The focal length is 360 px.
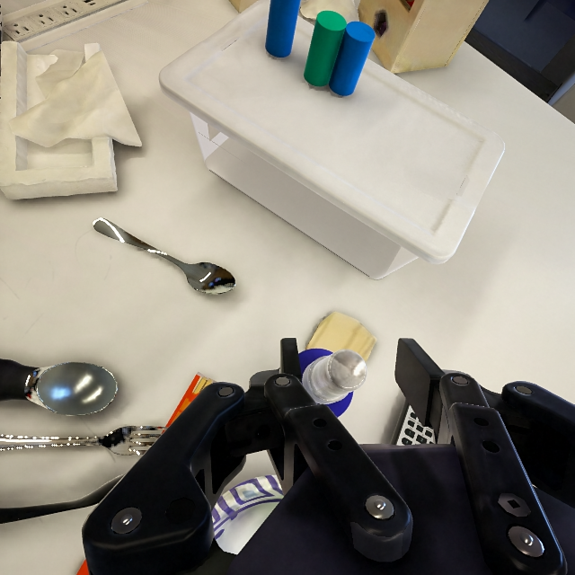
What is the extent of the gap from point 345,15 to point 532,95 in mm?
381

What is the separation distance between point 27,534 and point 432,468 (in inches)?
14.05

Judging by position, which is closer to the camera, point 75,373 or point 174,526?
point 174,526

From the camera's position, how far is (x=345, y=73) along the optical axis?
0.367 meters

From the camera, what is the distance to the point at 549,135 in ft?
2.109

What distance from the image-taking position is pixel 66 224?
404 mm

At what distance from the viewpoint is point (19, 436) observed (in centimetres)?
31.4

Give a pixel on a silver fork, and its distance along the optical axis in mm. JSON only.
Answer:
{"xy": [117, 440], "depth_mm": 328}

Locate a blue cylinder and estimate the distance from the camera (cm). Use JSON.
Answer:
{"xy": [361, 31], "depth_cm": 34.3}

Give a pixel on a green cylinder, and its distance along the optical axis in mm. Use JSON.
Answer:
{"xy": [321, 59], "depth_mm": 362}

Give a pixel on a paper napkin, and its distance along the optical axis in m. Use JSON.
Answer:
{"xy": [86, 111], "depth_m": 0.431}

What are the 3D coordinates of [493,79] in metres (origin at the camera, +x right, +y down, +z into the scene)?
(0.386, -0.389, 0.678)

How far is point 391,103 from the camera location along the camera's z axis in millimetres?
405

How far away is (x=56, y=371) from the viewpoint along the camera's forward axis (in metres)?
0.320

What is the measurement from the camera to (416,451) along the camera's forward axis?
0.305ft

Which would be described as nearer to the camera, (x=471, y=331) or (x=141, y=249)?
(x=141, y=249)

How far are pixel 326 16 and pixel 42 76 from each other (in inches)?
14.02

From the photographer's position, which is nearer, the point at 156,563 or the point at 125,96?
the point at 156,563

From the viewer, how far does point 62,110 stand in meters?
0.427

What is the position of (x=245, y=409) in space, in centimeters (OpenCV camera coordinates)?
(-1.3, 3.8, 11.3)

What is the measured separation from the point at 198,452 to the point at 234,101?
0.357 meters
